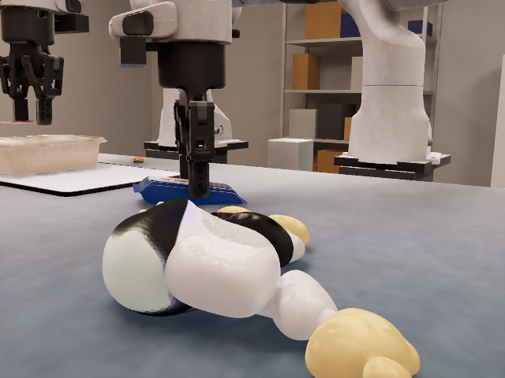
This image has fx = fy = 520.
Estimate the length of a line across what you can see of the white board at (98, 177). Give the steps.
True size ~ 23.7 cm
Opposite edges: (10, 187), (170, 170)
Apparent size = sqrt((170 - 10)**2 + (187 - 170)**2) = 161 px
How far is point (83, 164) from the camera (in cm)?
83.0
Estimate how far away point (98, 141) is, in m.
0.866
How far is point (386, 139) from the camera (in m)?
0.930
